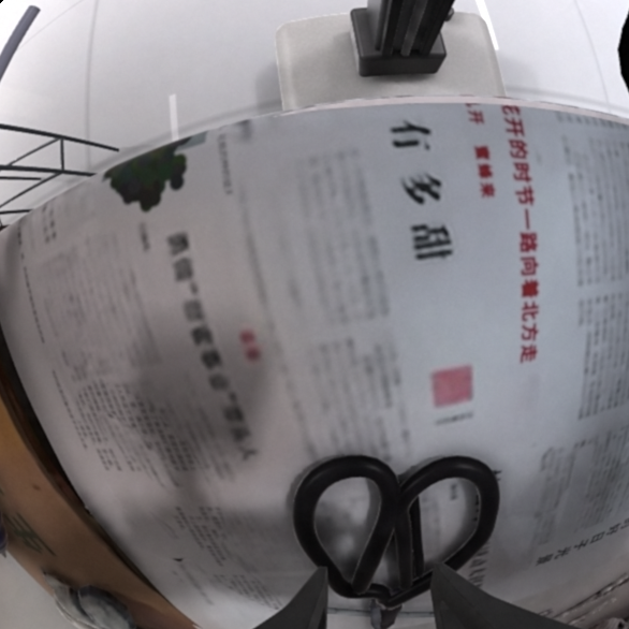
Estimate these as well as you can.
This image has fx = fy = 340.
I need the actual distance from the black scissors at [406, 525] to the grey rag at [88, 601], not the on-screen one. 237 mm.
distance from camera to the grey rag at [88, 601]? 139 mm.
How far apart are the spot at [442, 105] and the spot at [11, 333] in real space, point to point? 198 mm.
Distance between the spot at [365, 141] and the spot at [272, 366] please 76 mm.
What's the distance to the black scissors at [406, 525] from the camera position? 111 mm.
